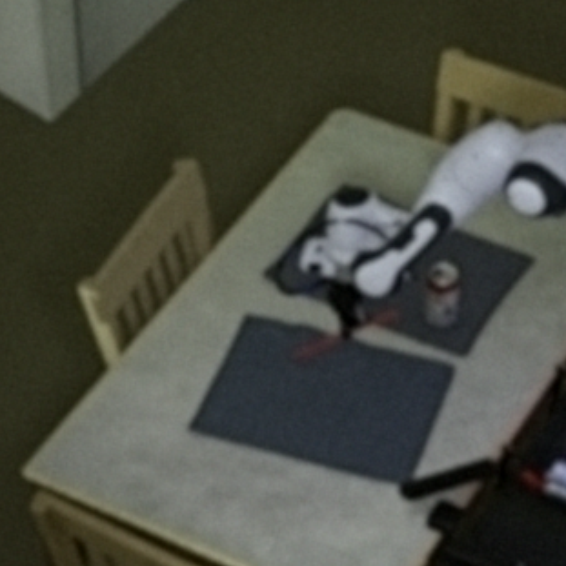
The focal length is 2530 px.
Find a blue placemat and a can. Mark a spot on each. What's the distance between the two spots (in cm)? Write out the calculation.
Blue placemat: at (390, 399), depth: about 477.4 cm
Can: at (444, 303), depth: about 485.5 cm
Difference across the image: about 21.3 cm
Depth difference = 485.5 - 477.4 = 8.1 cm
Total distance = sqrt(difference across the image^2 + depth difference^2) = sqrt(21.3^2 + 8.1^2) = 22.8 cm
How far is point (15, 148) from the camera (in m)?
6.448
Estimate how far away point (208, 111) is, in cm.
655.0
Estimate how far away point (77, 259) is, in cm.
615.2
